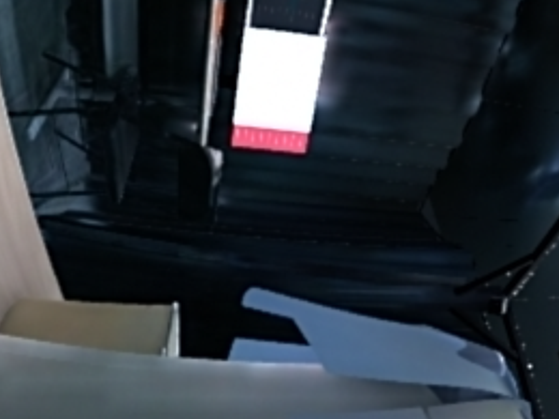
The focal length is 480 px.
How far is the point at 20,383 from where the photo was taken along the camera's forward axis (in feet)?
0.392

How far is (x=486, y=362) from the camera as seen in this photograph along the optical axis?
135 millimetres

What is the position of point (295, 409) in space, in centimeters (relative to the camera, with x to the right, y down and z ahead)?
(0.5, 5.8, 13.0)

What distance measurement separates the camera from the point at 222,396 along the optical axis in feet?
0.440

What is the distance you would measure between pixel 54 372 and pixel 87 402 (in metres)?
0.022

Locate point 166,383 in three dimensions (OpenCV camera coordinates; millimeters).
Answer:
(-34, 55, 139)

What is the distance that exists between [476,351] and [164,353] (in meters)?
0.230

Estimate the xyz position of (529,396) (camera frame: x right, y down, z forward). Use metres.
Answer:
(1.000, 0.775, 1.646)

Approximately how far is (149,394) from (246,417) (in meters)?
0.029

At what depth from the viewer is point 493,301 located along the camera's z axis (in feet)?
6.021

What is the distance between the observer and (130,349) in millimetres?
314

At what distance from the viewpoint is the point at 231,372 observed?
0.156 metres

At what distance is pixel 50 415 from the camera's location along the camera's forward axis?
0.108 m

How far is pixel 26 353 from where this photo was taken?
0.145m

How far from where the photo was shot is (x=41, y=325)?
12.32 inches

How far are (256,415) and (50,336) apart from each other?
0.796 ft
